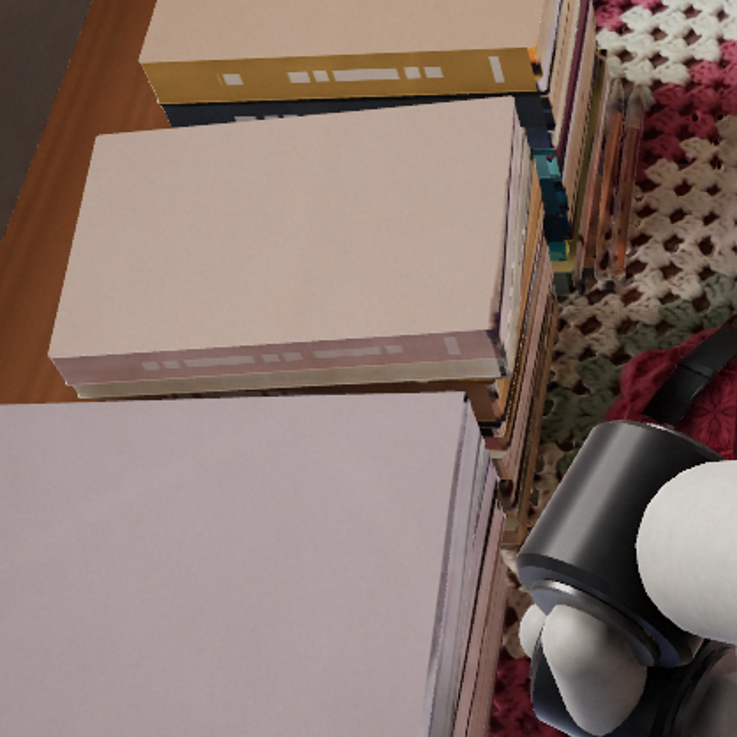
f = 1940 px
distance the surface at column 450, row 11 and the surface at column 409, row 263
Approx. 158 millimetres
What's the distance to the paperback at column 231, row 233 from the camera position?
Approx. 935 millimetres
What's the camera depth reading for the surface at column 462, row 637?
Approx. 838 millimetres
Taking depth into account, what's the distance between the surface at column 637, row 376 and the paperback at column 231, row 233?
Approx. 241 millimetres
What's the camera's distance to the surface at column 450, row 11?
Approx. 984 millimetres
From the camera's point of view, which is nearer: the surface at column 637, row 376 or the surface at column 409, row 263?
The surface at column 409, row 263
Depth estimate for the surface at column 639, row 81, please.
Approx. 1165 millimetres
